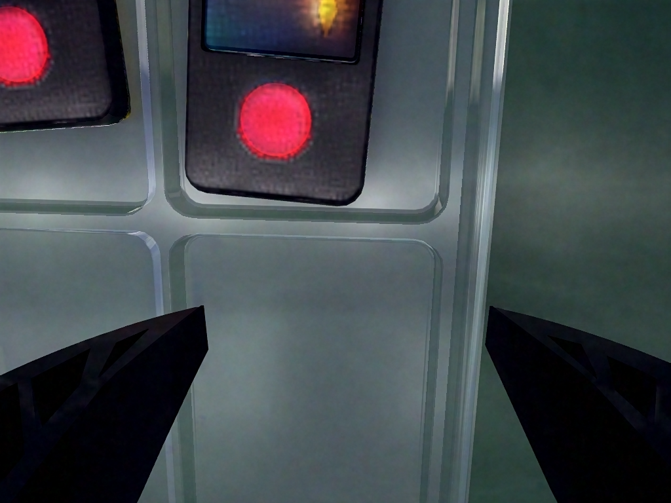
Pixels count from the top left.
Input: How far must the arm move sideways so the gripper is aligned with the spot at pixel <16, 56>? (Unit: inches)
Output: 3.7 in left
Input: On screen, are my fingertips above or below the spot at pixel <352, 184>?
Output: Below
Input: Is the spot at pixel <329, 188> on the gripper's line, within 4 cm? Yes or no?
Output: Yes
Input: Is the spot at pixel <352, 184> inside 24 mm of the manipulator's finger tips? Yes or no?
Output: No
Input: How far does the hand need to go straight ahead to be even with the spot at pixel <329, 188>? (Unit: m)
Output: Approximately 0.047 m
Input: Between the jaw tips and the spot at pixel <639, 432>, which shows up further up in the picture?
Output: The jaw tips
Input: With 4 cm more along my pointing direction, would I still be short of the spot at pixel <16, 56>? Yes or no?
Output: Yes
